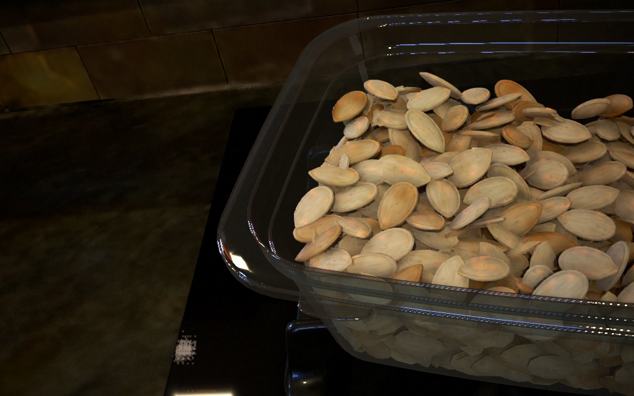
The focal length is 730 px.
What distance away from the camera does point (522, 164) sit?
0.274 metres

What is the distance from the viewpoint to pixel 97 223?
0.428 meters

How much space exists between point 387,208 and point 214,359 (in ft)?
0.459

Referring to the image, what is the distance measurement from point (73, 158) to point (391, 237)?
310 millimetres

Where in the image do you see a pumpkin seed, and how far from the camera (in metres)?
(403, 140), 0.271 metres

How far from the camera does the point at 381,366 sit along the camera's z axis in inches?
12.53

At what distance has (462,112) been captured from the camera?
0.873 feet

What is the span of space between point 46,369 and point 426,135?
0.221 metres

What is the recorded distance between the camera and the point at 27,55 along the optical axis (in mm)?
498

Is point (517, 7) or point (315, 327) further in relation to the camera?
point (517, 7)

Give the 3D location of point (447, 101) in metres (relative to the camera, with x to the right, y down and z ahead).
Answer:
(0.050, -0.037, 0.281)

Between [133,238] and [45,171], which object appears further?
[45,171]

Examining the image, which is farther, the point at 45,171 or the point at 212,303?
the point at 45,171

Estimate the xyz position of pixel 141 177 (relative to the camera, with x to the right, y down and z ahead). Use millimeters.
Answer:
(-108, -12, 451)

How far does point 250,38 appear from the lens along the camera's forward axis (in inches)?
18.73

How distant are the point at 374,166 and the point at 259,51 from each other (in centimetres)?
25.2

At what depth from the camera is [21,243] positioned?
0.427m

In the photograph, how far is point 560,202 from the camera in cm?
24.0
